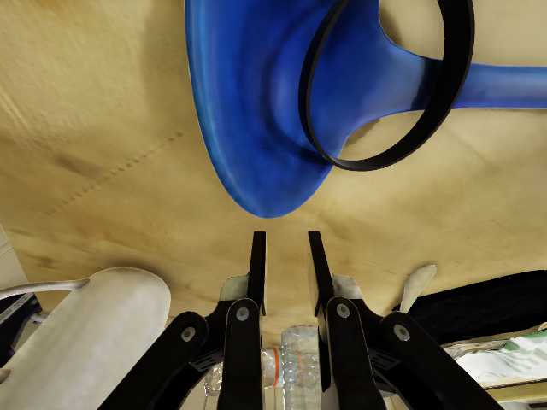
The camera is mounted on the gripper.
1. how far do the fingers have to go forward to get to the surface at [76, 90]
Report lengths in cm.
Close to 2.8 cm.
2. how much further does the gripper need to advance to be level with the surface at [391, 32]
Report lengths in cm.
Close to 2.8 cm.
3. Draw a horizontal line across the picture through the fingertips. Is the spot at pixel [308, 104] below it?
No.
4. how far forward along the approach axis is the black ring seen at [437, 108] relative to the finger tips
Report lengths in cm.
Something like 0.8 cm.
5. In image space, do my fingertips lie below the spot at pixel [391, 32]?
Yes.
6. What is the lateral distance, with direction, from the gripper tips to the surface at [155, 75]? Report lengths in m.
0.060 m to the left, approximately.
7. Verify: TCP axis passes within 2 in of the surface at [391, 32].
No
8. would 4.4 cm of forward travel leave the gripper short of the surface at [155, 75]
No
